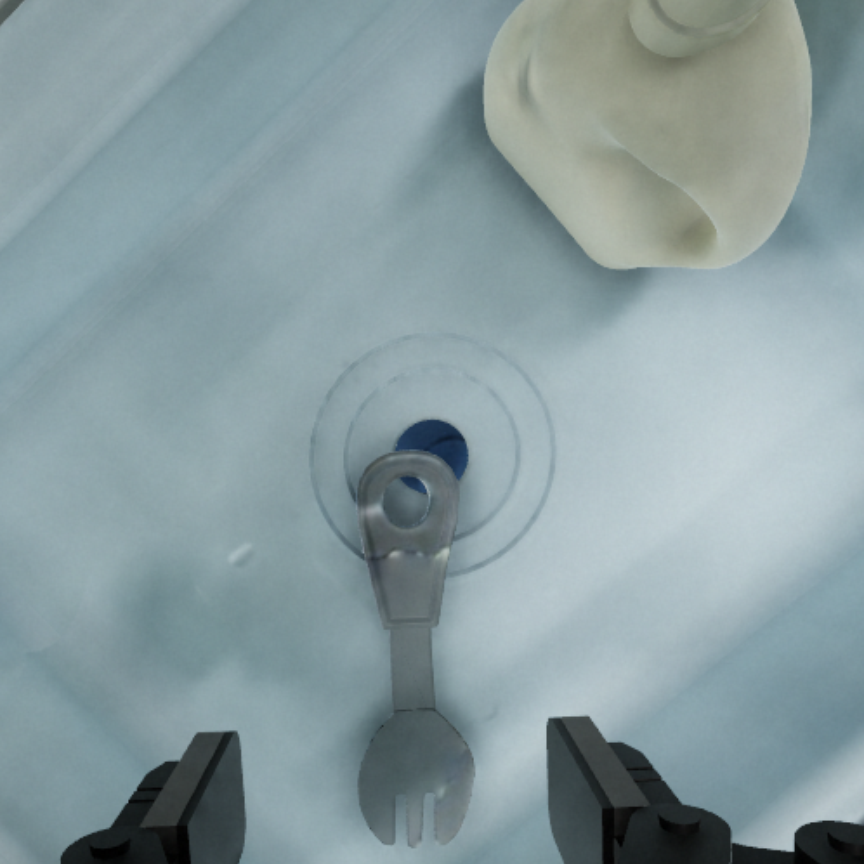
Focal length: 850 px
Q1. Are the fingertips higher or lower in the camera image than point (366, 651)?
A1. The fingertips are lower in the camera image.

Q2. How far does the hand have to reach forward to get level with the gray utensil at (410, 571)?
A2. Estimated 6.2 centimeters.

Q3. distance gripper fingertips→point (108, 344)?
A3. It's 11.8 centimeters.

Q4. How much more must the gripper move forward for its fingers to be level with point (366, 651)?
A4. 6.6 centimeters along the approach axis.

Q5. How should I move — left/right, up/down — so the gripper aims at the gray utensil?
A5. 0.4 centimeters right and 2.5 centimeters up to line up with the gray utensil.

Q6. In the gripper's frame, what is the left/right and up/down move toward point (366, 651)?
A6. Move 0.6 centimeters left and 0.4 centimeters up to align with point (366, 651).

